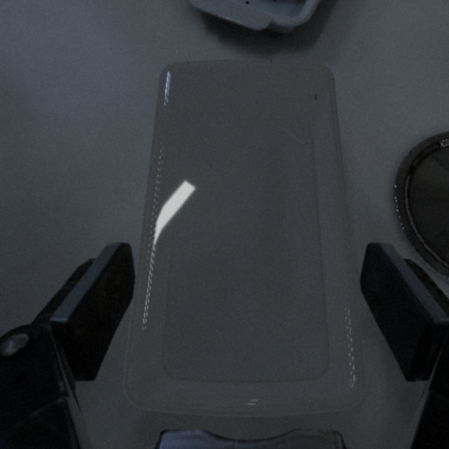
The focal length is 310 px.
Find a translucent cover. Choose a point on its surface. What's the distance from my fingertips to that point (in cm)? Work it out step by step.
Where the fingertips would meet: at (249, 244), depth ≈ 12.2 cm
Translucent cover: at (252, 337), depth ≈ 9.7 cm
Ahead = object depth - fingertip depth = 9.7 - 12.2 = -2.5 cm
Right of the fingertips ≈ 0.1 cm
Down from the fingertips ≈ 2.6 cm
Straight-line distance = sqrt(ahead^2 + right^2 + down^2) = sqrt((-2.5)^2 + 0.1^2 + 2.6^2) = 3.6 cm
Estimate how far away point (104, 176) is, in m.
0.184
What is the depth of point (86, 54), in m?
0.214
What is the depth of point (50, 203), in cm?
17.9
